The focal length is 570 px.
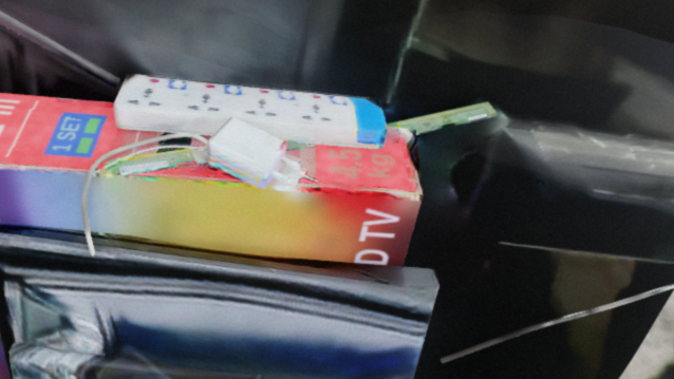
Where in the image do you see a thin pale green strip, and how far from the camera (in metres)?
(157, 160), 0.542 metres

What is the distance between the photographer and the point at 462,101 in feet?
2.26

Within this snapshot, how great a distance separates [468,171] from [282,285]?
0.31 metres

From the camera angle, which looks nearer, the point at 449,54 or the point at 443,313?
the point at 449,54

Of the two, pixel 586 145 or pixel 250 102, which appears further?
pixel 586 145

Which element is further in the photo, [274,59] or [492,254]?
[492,254]

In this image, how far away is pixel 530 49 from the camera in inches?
25.82

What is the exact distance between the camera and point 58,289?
562 mm

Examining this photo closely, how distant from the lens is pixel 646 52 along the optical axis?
2.178ft

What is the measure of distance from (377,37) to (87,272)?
15.17 inches

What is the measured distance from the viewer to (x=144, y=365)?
60.3 centimetres

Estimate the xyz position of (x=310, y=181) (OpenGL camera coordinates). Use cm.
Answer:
(-2.6, 0.8, -55.4)

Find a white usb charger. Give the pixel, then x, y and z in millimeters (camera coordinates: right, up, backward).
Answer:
(258, 153), at (-72, 33, -528)

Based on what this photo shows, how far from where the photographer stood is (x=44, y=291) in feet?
1.85

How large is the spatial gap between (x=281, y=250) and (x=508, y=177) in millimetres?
340

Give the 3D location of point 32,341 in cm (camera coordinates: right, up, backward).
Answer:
(-31.3, -15.7, -59.4)

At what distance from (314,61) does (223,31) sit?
0.332ft

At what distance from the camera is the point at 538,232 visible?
0.81 m

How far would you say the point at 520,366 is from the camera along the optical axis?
0.98m

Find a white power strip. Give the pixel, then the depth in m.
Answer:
[181, 113], 0.566 m
